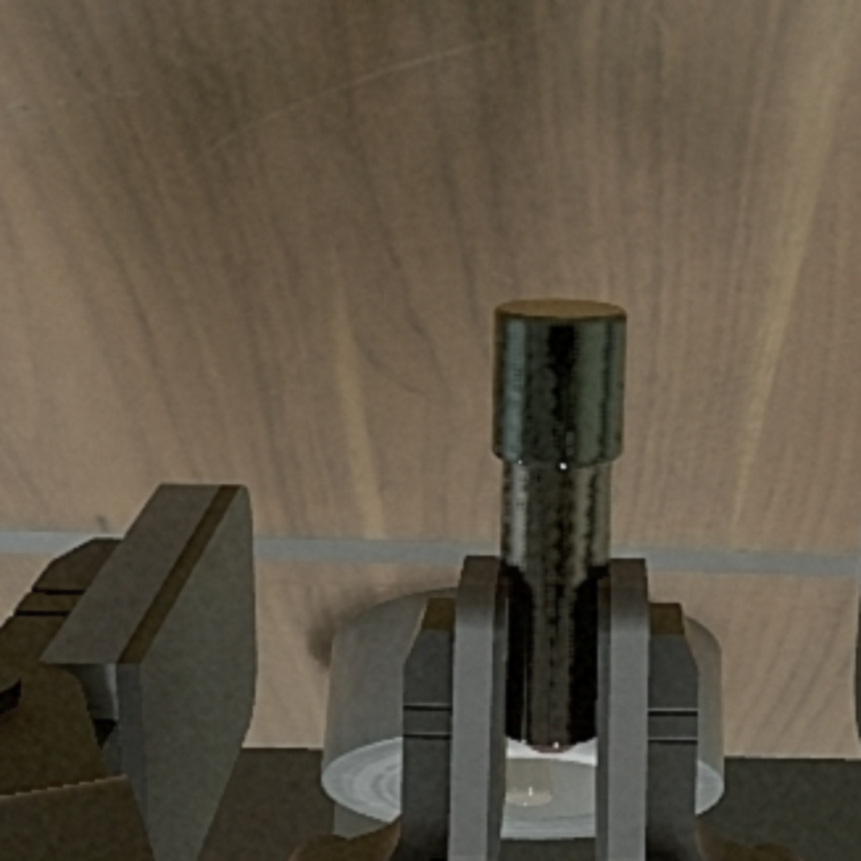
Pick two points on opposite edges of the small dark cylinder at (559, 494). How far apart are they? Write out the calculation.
True span ≈ 6.2 cm
Edges: (559, 297), (559, 753)
Span in pixels = 753 − 297 = 456 px
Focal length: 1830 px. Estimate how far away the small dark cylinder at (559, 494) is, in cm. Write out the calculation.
Depth = focal length × true span ÷ span in pixels = 1830 × 6.2 ÷ 456 = 24.9 cm
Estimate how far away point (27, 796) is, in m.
0.090
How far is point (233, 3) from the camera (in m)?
0.338
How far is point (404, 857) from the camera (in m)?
0.250
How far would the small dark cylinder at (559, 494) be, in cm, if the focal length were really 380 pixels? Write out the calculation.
Depth = focal length × true span ÷ span in pixels = 380 × 6.2 ÷ 456 = 5.2 cm
